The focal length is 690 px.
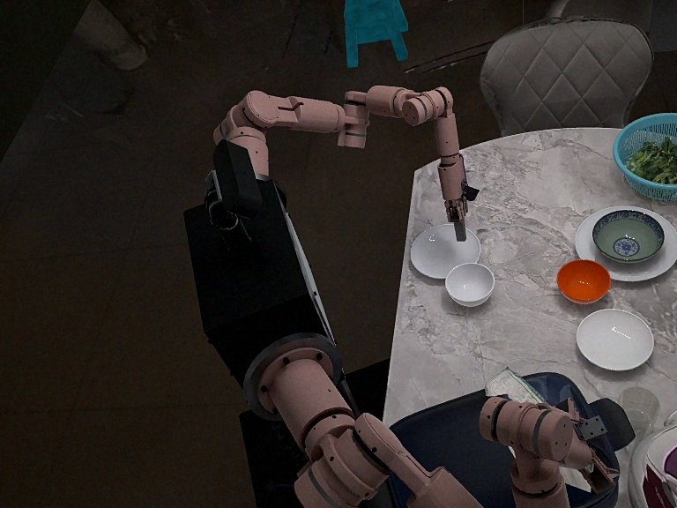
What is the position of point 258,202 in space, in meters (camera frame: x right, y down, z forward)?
(-0.119, -0.077, 1.029)

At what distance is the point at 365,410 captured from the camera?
78.06 inches

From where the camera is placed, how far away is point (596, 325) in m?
1.506

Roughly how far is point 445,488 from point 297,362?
0.297 metres

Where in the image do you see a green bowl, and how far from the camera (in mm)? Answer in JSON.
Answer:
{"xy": [636, 241], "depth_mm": 1623}

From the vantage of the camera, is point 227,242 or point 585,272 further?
point 585,272

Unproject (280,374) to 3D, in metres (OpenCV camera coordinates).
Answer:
(-0.089, 0.186, 1.062)

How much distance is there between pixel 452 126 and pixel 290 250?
0.555 metres

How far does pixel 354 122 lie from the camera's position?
5.418ft

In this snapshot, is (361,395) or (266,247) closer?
(266,247)

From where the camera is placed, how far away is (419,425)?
127.5cm

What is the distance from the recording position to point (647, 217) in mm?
1608

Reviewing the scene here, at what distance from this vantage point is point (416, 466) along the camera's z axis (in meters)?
0.946

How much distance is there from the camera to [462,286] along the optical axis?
65.30 inches

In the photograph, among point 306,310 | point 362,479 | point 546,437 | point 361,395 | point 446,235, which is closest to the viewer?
point 546,437

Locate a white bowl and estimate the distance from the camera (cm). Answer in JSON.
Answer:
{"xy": [469, 281], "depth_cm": 166.0}

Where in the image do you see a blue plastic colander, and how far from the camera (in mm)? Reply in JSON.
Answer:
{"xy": [618, 154], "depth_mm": 1703}

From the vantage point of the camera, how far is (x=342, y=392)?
147.4cm

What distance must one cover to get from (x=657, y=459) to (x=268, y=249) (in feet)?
2.379

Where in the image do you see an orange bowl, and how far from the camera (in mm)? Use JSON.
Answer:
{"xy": [592, 278], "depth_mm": 1583}

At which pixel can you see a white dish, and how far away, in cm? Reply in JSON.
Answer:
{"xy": [631, 340], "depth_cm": 147.2}

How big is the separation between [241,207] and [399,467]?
43.1 cm
